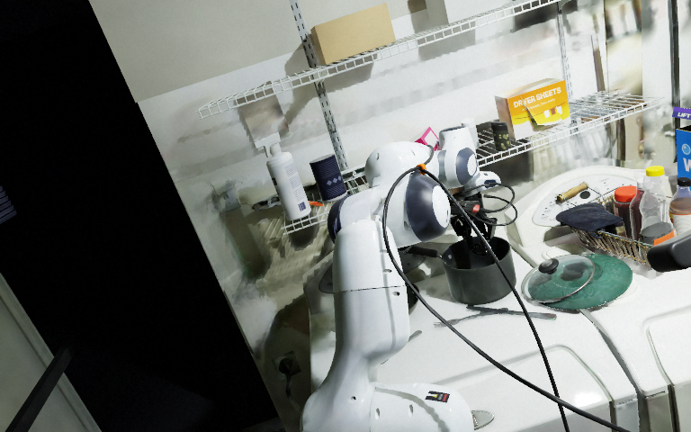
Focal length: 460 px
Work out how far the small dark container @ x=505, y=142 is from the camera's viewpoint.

It's about 4 feet away.

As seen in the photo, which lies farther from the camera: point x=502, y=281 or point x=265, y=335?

Looks like point x=265, y=335.

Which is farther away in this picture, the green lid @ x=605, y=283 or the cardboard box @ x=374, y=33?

The cardboard box lies farther out.

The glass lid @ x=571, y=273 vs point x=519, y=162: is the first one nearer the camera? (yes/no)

yes

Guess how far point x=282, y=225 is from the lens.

Maybe 6 feet.

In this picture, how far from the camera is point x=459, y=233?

Its depth is about 4 feet.

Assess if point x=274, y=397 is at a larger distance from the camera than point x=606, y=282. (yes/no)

yes

